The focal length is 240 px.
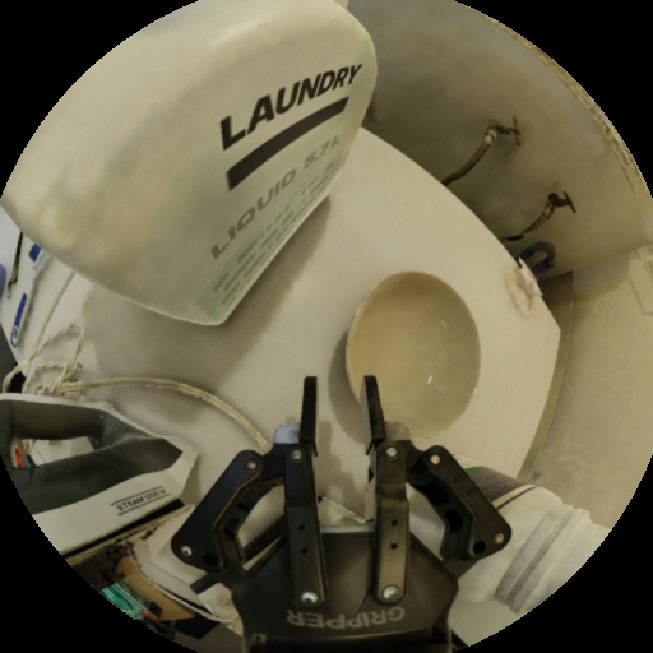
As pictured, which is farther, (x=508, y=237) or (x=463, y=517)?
(x=508, y=237)

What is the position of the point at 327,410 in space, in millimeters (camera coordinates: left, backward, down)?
(-1, -211, 76)

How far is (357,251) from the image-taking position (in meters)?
0.24

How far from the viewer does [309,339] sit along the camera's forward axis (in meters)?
0.22

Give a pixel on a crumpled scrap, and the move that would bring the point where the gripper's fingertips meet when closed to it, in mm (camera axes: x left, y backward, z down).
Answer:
[526,286], offset (-305, -155, -96)

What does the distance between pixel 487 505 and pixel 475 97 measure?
63.4 cm

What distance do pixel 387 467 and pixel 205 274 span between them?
0.12m

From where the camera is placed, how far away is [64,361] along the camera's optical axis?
0.15 m

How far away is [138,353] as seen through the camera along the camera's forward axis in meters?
0.18

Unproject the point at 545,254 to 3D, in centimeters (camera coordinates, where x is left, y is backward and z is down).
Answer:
(-63.3, -47.4, -20.9)

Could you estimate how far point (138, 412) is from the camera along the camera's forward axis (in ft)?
0.56

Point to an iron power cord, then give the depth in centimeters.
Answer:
[246,427], 18.1 centimeters

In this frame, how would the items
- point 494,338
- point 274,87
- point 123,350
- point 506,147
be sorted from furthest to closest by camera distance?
point 506,147 → point 494,338 → point 123,350 → point 274,87

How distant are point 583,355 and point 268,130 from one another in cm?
66.0

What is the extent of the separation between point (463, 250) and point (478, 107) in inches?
15.13

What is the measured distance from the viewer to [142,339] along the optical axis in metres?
0.18

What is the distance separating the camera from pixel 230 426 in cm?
19.0

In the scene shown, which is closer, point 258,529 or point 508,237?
point 258,529

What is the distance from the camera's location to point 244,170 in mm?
75
